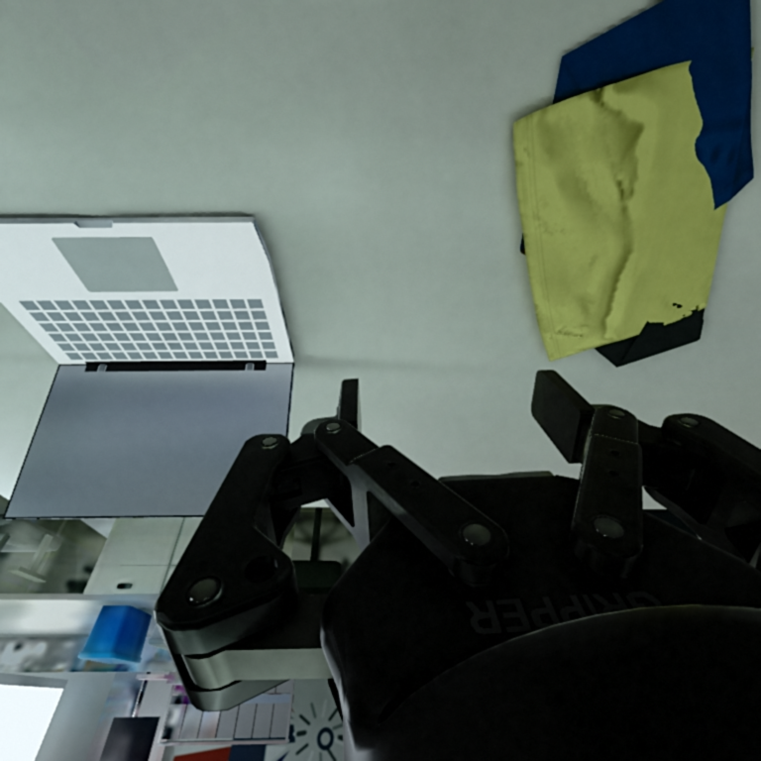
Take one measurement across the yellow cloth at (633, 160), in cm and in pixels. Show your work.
Real size ≈ 45.5 cm
Edge pixels: (633, 17), (633, 362)
Size in pixels = 362 − 17 = 345 px
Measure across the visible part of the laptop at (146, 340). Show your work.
Real size ≈ 40.2 cm
Edge pixels: (146, 218), (148, 518)
Size in pixels = √((148 − 146)² + (518 − 218)²) = 300 px
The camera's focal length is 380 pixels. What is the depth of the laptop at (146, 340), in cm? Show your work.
Distance = focal length × real size ÷ size in pixels = 380 × 40.2 ÷ 300 = 50.9 cm
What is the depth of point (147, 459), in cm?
57.5
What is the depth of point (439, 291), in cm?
55.2
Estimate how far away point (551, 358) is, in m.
0.636
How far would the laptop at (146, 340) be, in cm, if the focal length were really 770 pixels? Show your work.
Distance = focal length × real size ÷ size in pixels = 770 × 40.2 ÷ 300 = 103.2 cm
